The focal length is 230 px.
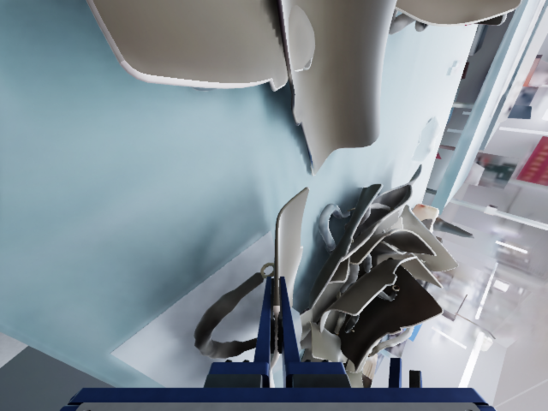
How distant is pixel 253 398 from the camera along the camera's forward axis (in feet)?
0.275

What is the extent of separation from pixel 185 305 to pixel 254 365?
7.95 inches

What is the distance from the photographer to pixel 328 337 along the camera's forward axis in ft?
1.882

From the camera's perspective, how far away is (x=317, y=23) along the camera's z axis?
8.25 inches

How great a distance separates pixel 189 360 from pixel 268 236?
0.200 metres

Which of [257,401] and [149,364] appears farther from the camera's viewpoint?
[149,364]

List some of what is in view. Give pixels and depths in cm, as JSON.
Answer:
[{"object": "taupe bag panel", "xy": [288, 263], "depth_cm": 30.4}]

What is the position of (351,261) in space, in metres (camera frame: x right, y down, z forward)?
(0.158, 0.114, 0.464)

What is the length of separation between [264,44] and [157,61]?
0.301 feet

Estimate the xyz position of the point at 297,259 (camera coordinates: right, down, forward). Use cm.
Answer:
(3.5, 8.0, 33.4)

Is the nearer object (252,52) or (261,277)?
(252,52)

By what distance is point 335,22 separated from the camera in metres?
0.210

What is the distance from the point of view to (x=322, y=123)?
1.041 ft

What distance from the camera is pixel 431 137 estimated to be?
73.3 cm

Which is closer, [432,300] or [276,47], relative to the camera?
[276,47]

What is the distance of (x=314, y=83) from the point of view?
263mm

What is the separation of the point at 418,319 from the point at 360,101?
503mm

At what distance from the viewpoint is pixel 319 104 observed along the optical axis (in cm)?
29.2
